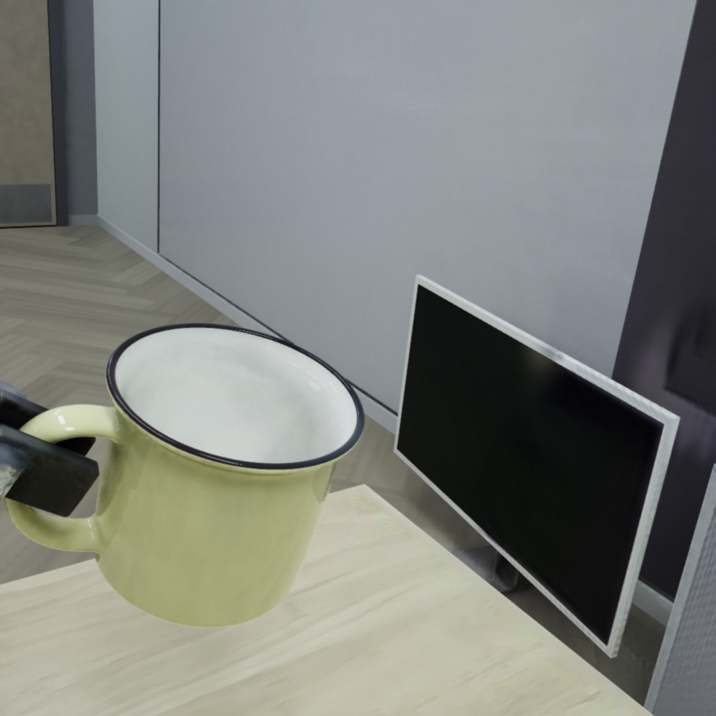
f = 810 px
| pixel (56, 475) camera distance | 0.9 feet. |
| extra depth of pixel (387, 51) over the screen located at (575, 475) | 2.4 feet. |
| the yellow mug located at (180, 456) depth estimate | 0.9 feet. |
